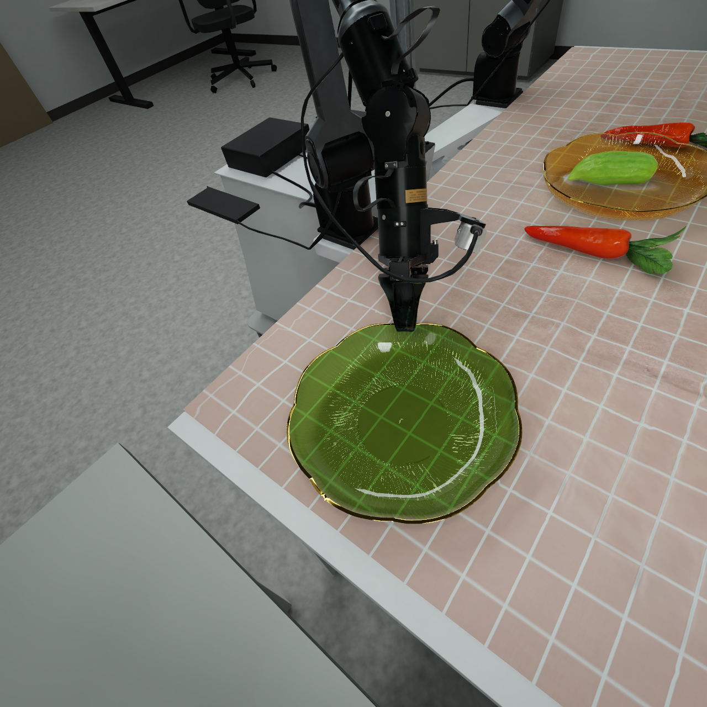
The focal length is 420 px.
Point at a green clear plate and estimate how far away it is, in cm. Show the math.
Position in the image: (404, 422)
Endpoints: (287, 423), (521, 423)
Size in the image = 521 - 287 = 234 px
True size ~ 24.9 cm
Depth = focal length * true size / size in the image = 420 * 24.9 / 234 = 44.7 cm
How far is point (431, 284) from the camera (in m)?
0.622
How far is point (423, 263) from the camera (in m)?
0.480
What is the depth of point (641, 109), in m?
0.862
